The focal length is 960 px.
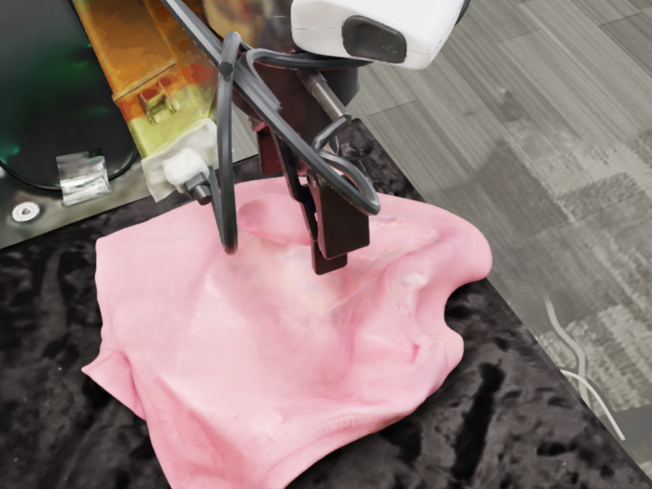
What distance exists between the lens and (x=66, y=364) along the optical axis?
0.633m

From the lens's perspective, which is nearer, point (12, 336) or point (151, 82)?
point (151, 82)

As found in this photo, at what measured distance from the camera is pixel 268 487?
1.790 feet

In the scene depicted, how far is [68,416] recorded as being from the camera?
0.604 meters

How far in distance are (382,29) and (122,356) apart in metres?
0.286

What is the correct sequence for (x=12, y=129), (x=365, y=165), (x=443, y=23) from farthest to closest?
(x=12, y=129) > (x=365, y=165) > (x=443, y=23)

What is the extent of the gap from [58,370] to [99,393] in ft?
0.113

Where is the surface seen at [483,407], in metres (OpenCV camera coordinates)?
(0.099, 0.102, 0.605)

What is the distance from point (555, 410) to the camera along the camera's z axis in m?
0.602

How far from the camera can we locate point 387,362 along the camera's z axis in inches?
22.90

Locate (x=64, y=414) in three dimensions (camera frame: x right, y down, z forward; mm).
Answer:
(-165, 107, 605)

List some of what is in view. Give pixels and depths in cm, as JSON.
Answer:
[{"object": "washer", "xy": [20, 218], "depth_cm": 77.9}]

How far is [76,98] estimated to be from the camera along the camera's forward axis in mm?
878

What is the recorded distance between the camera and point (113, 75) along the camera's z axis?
0.469 m

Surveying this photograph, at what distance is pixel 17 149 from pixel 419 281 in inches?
16.52

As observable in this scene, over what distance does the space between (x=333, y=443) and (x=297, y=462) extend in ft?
0.085

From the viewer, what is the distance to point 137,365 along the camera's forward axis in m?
0.591

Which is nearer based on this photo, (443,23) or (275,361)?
(443,23)
